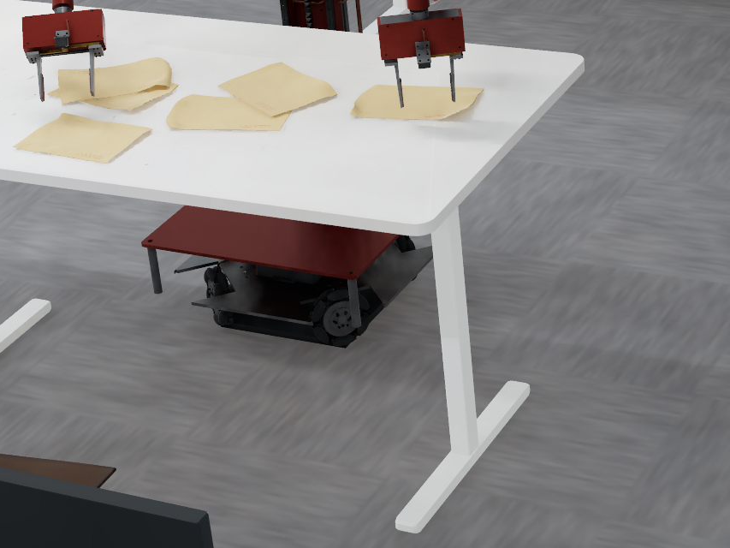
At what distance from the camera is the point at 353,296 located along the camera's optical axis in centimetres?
493.3

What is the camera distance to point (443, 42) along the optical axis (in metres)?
4.257

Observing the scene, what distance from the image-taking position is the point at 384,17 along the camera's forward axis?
4.267 meters

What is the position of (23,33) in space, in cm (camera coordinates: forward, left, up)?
(448.8, 68.9, 48.5)

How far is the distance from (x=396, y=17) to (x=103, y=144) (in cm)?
64.3

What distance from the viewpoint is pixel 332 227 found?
512.0 cm

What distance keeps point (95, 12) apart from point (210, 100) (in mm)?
292

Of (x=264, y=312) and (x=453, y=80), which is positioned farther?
(x=264, y=312)

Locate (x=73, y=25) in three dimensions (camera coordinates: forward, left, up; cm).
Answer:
(449.0, 58.9, 50.2)

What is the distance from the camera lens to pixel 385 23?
424.0cm

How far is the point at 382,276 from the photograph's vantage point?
517.5 cm

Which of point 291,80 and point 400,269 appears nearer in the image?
point 291,80

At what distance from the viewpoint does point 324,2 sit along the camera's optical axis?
16.801ft

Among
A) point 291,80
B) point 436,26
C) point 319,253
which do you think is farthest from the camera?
point 319,253

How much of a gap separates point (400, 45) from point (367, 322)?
1032 millimetres

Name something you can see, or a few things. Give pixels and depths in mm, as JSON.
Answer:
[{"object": "tan envelope", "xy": [189, 119], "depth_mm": 4474}]

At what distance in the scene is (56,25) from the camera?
4.492m

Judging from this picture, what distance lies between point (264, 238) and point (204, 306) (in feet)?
0.697
